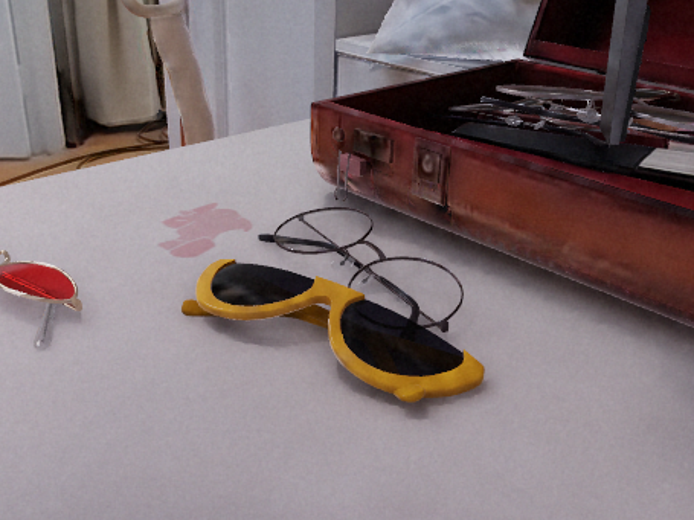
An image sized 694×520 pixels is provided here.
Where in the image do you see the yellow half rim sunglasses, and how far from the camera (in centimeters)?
(380, 360), 30.7 centimeters

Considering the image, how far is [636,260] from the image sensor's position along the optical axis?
340mm

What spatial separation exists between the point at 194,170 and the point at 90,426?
272 millimetres

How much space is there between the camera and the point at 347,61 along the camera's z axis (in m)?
0.94

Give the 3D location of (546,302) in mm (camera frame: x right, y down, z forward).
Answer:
(96, 20, 374)

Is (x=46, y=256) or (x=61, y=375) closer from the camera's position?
(x=61, y=375)

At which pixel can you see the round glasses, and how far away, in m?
[328,232], 0.406 m

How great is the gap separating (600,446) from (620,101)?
0.429ft

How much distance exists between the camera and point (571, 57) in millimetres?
578

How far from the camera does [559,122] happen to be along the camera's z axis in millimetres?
460

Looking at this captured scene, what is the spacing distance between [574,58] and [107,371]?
42.2cm

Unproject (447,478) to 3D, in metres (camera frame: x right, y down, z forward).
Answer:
(0.034, 0.073, 0.262)

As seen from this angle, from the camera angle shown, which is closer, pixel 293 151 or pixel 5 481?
pixel 5 481

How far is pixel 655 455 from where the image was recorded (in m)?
0.28

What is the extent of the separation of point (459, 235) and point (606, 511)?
21.4cm

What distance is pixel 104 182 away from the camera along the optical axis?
499 mm

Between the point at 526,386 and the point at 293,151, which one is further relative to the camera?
the point at 293,151

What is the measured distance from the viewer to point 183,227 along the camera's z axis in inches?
17.26

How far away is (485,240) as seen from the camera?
0.41 meters
